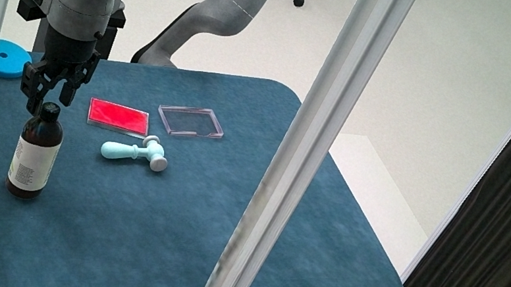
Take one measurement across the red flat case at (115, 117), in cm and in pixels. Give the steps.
Real size ≈ 12.3 cm
Endpoints: (88, 110), (148, 126)
Apparent size = √((148 - 88)² + (126 - 110)²) = 62 px
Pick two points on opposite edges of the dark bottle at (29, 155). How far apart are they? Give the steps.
Real size ≈ 6.5 cm
Endpoints: (15, 150), (53, 164)
Apparent size = √((53 - 15)² + (164 - 150)²) = 40 px
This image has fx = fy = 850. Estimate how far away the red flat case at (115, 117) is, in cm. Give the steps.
Depth = focal length × real size / apparent size = 850 × 12.3 / 62 = 168.6 cm
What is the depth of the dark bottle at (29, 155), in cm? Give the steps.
Depth = focal length × real size / apparent size = 850 × 6.5 / 40 = 138.1 cm
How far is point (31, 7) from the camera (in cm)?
125.4
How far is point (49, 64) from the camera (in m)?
1.274
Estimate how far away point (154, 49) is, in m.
2.079
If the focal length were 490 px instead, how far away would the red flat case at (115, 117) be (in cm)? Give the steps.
Depth = focal length × real size / apparent size = 490 × 12.3 / 62 = 97.2 cm
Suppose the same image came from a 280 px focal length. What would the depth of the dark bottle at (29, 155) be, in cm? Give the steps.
Depth = focal length × real size / apparent size = 280 × 6.5 / 40 = 45.5 cm
